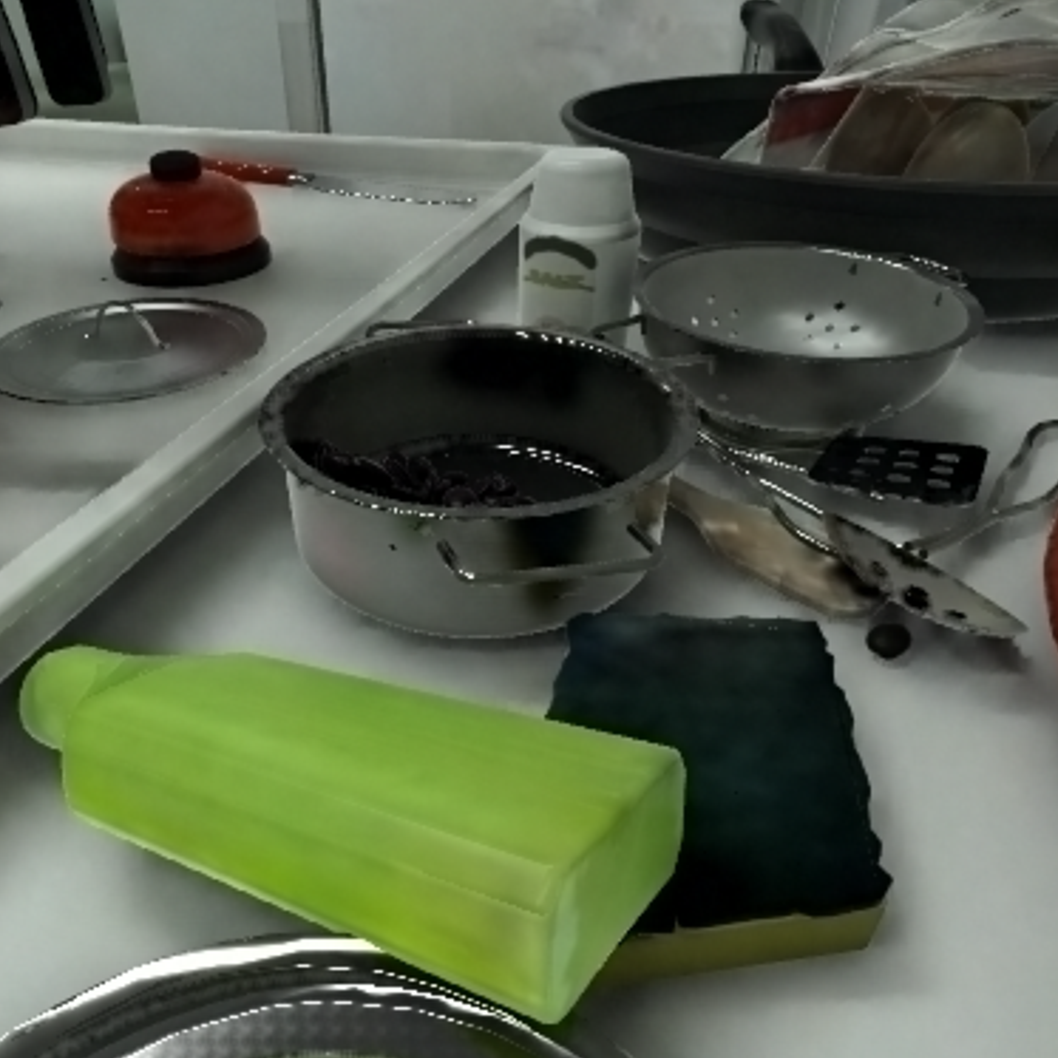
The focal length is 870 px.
Straight-line distance, the white towel seen at (934, 35) to the steel pot seen at (443, 568)?
a. 0.199 m
b. 0.319 m
b.
The orange dome: how wide?
a. 0.063 m
b. 0.117 m
a.
How far away does the orange dome sit from the point where this was shot?
a. 0.169 m
b. 0.784 m
c. 0.079 m
d. 0.364 m
d.
